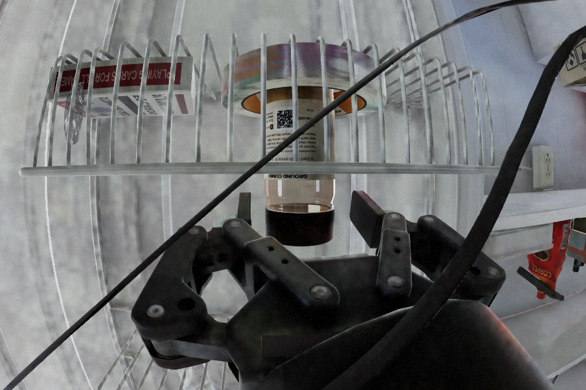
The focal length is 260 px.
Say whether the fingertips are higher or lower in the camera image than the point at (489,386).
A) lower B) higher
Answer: B) higher
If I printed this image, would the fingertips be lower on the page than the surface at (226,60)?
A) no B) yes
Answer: B) yes
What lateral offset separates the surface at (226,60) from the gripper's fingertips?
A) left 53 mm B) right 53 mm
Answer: A) left 53 mm
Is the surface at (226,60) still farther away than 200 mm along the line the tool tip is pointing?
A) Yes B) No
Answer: B) No
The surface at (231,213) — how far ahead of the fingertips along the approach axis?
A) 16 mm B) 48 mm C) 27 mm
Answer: B) 48 mm
